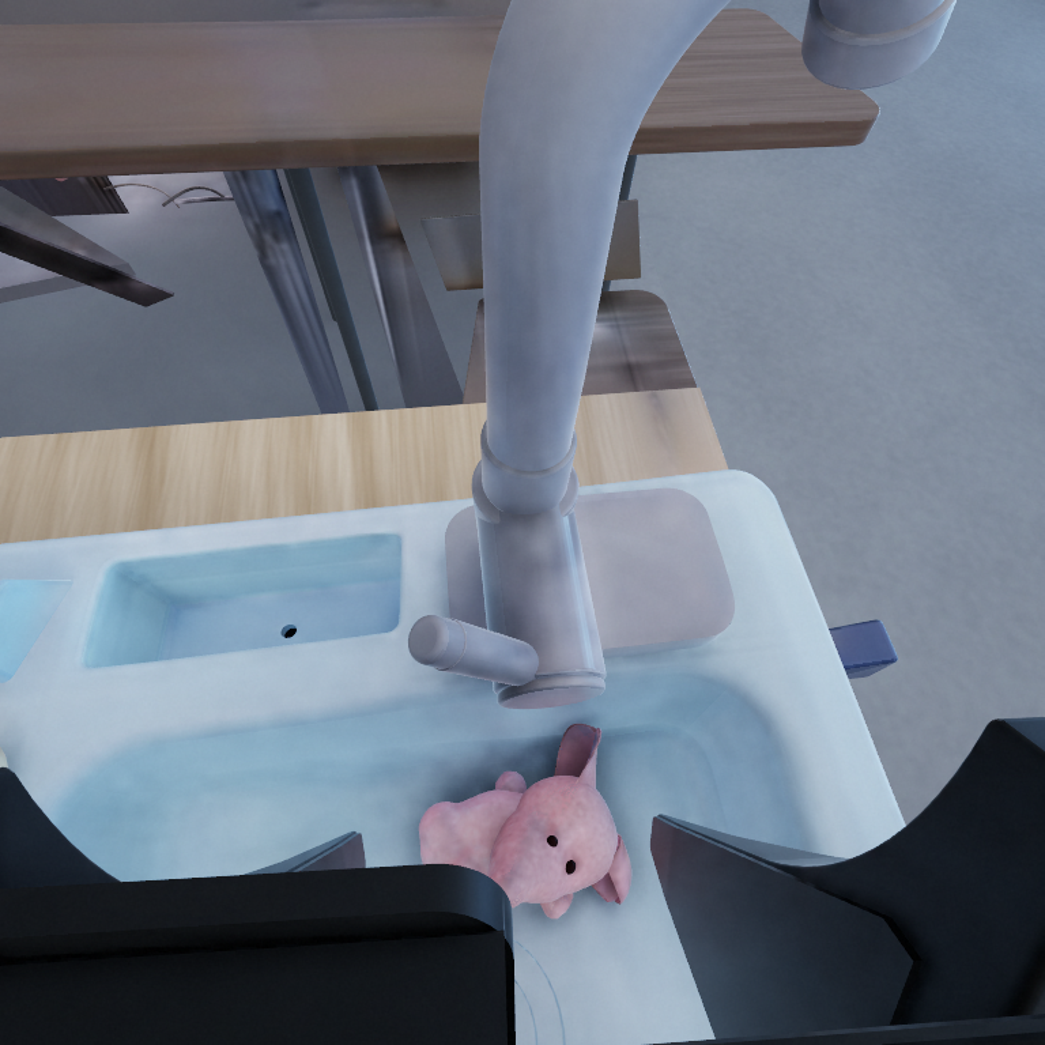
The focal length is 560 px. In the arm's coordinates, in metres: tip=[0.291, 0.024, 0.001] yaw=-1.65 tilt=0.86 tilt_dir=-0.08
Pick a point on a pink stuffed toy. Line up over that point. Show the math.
Pink stuffed toy: pixel (536, 822)
Spot straight below the gripper: (507, 835)
Offset right in the picture ≈ 0.009 m
Offset up in the picture ≈ 0.003 m
Picture right, in the arm's axes = (cos(yaw), sin(yaw)) = (cos(-1.65), sin(-1.65)) = (-0.079, -0.997)
Picture up, in the arm's axes = (-sin(yaw), cos(yaw)) = (0.997, -0.079)
Move = offset right × picture right + offset up × picture up = 0.009 × (-0.079, -0.997) + 0.003 × (0.997, -0.079) = (0.002, -0.009) m
Target = tip + move = (0.291, 0.024) + (0.002, -0.009) = (0.293, 0.015) m
Distance to move = √(0.002² + (-0.009)²) = 0.009 m
Already lined up (within 0.02 m)? 0.009 < 0.02, so yes
